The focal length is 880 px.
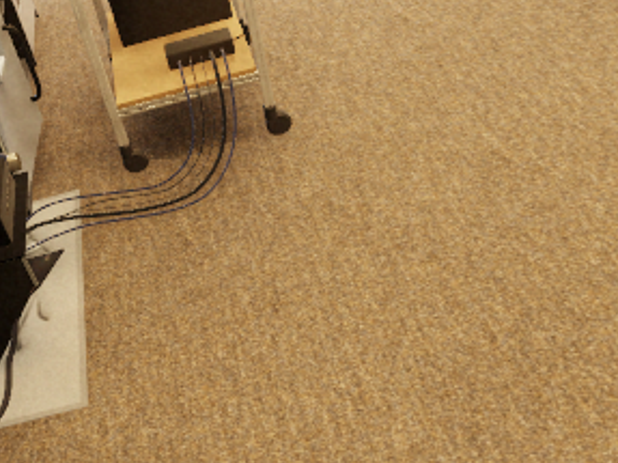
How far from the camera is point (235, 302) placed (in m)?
1.488

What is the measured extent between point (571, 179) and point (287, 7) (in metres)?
0.973

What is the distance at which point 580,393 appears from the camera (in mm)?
1262

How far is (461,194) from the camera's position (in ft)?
5.315

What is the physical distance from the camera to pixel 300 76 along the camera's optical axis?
2.018 meters

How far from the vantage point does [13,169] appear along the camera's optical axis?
1.428m

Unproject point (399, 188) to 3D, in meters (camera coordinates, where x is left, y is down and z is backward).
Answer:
(-0.161, -0.078, -1.660)

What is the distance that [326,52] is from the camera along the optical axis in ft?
6.824

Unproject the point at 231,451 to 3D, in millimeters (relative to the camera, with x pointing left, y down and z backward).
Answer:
(112, 316, -1255)

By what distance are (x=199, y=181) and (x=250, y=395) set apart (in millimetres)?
576

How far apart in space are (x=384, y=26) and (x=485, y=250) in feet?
2.669

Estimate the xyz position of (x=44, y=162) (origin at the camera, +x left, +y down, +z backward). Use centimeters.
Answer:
(59.0, -15.5, -191.5)

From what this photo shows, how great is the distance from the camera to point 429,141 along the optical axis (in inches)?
69.18

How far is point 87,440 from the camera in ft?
4.268

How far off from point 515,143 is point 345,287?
1.534ft

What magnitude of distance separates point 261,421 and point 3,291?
52.6 cm

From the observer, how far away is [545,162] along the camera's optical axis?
165.5 cm
